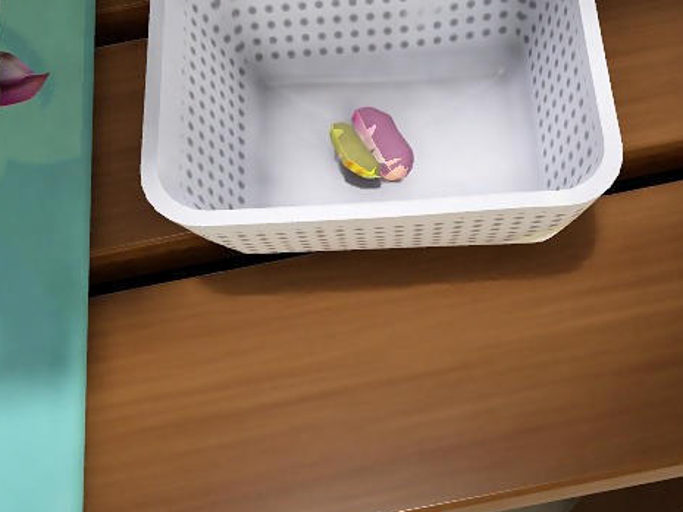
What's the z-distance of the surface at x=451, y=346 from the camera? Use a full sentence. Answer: The depth at the surface at x=451, y=346 is 0.224 metres.
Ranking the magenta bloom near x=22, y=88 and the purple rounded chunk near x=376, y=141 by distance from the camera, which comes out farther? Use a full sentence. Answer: Of the magenta bloom near x=22, y=88 and the purple rounded chunk near x=376, y=141, the camera is farther from the purple rounded chunk.
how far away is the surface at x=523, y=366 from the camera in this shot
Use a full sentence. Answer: The surface at x=523, y=366 sits 0.221 metres from the camera.
